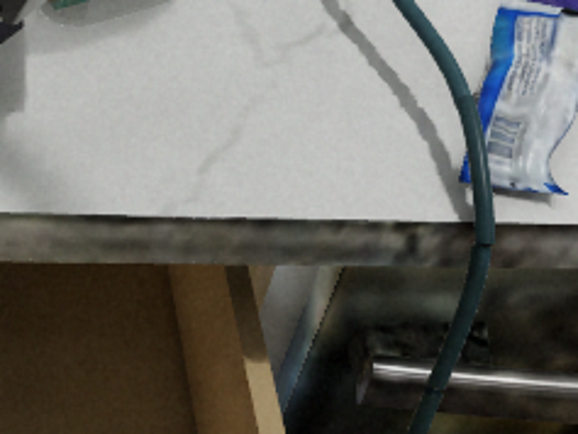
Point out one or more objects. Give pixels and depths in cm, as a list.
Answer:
- blue white packet (525, 32): 76.6 cm

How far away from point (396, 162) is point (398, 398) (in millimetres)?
121

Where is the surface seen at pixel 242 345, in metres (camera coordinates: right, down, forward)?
(-0.022, 0.059, 0.727)

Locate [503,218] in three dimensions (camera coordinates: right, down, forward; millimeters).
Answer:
(93, 0, 690)

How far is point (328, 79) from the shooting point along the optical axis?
725 mm

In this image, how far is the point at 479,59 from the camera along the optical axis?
0.76m

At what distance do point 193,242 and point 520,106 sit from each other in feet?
0.56

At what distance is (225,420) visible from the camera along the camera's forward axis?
749 millimetres

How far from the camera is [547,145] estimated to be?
28.03 inches

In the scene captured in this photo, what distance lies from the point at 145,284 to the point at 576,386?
0.24m

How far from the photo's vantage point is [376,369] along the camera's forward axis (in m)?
0.74

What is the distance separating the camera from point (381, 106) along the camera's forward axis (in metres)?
0.72

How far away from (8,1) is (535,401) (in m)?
0.39

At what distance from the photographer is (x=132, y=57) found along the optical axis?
703 mm

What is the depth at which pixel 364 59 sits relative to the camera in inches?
29.16
